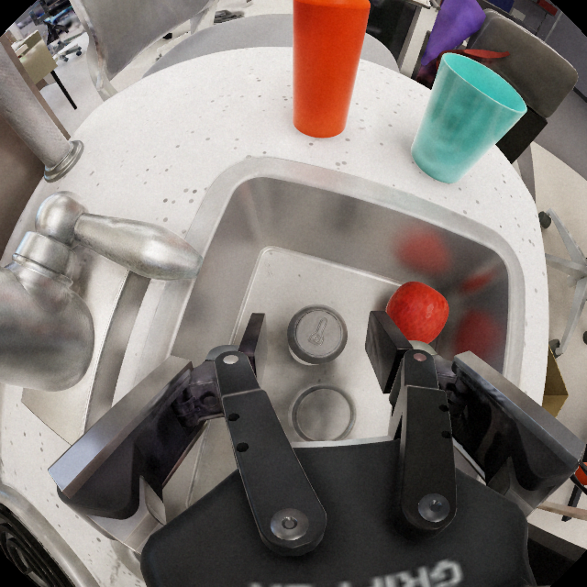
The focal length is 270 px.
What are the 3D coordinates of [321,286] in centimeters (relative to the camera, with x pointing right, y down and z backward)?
(1.9, -0.5, -18.4)

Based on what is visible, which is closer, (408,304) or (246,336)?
(246,336)

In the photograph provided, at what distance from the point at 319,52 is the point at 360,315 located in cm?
15.7

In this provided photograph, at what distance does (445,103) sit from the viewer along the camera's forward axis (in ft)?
0.29

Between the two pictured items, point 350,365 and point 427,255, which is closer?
point 427,255

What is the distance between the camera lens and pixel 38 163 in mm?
128

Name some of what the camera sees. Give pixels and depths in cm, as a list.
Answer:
- turquoise cup (488,103): 7.0 cm
- faucet handle (58,211): 6.7 cm
- dark gray cylinder (320,335): 12.0 cm

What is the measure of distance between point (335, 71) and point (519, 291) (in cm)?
15.0

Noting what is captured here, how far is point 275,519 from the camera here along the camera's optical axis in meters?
0.03

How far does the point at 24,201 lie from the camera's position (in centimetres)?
12.8

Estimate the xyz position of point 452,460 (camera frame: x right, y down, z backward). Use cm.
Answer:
(3.1, 3.3, -3.9)

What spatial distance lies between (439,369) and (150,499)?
94 millimetres

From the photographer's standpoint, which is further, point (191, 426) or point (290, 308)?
point (290, 308)

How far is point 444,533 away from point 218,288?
0.14 meters

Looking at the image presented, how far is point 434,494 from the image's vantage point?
0.108ft

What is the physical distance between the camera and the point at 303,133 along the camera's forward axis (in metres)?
0.14

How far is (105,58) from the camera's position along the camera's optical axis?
192mm

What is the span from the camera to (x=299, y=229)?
0.538 ft
